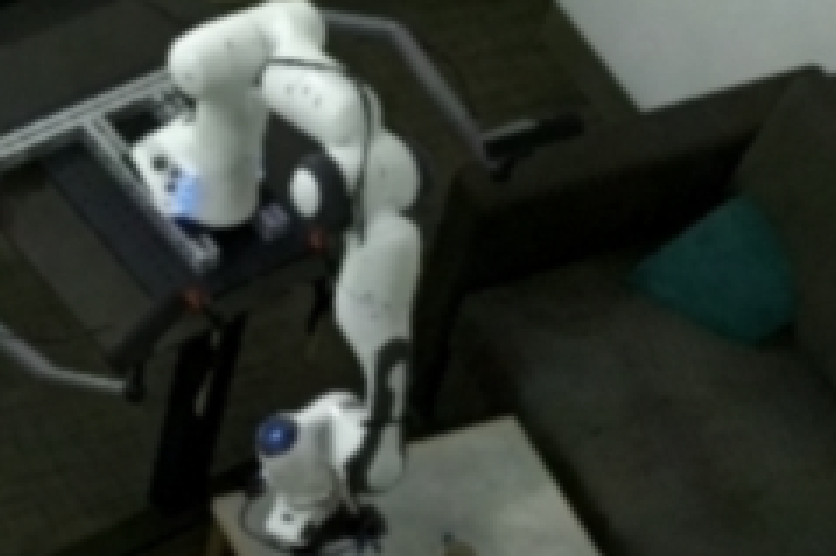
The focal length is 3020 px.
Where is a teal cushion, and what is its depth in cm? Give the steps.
Position in the image: (753, 271)
Edges: (683, 234), (755, 342)
Size in the image = sqrt((755 - 683)^2 + (342 - 234)^2) = 130 px
Physical size: about 22.7 cm
Depth = focal length * physical size / size in the image = 3020 * 22.7 / 130 = 527.3 cm
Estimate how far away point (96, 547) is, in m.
5.282
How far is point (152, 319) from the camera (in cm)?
432.9
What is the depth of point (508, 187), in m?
5.172
